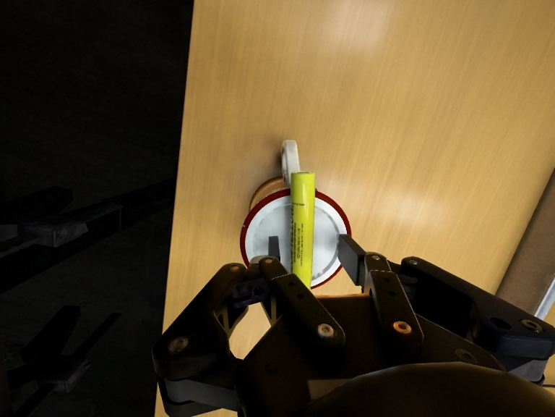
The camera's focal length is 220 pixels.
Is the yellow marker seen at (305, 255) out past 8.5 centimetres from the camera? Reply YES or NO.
YES
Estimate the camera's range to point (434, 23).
22.0 centimetres
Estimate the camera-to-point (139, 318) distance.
115.6 centimetres
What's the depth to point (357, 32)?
21.8 centimetres
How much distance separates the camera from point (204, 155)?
24.3 centimetres
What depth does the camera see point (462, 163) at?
26.0 centimetres
